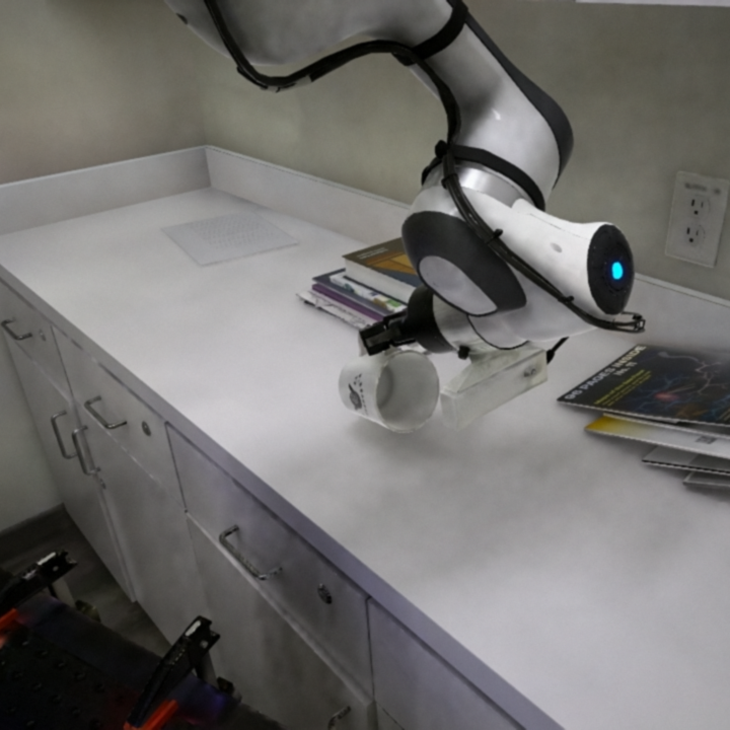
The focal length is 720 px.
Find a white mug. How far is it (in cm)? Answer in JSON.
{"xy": [363, 388], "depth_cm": 80.4}
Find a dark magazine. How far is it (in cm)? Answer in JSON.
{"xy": [629, 379], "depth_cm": 95.2}
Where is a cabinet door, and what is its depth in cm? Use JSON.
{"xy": [58, 422], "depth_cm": 153.9}
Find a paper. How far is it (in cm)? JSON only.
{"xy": [243, 236], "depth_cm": 154.2}
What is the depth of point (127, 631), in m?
1.701
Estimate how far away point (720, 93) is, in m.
0.878
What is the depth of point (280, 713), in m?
1.082
